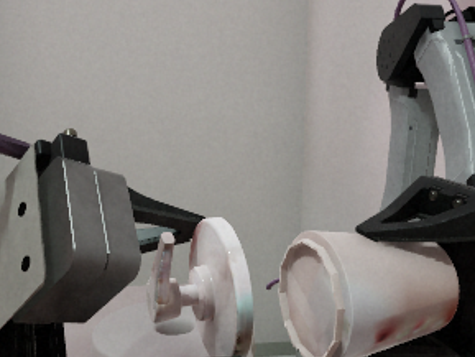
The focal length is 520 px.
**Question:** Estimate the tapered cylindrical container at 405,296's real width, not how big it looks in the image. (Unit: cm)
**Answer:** 7

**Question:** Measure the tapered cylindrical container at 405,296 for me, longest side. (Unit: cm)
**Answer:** 10

